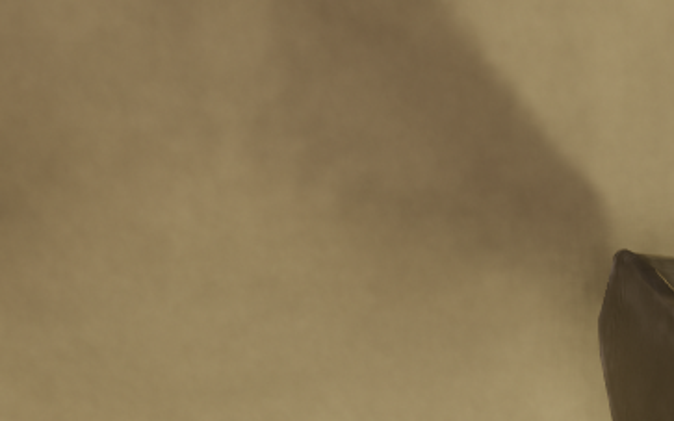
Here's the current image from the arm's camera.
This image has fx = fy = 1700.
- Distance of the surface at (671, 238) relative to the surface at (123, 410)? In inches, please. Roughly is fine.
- 2 inches
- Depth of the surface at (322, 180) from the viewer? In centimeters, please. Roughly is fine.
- 15 centimeters
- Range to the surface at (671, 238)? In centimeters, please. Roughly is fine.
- 16 centimeters
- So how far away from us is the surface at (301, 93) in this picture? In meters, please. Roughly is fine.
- 0.15 meters
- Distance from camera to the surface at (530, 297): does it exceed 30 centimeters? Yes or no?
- no
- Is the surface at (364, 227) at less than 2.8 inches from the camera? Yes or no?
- no
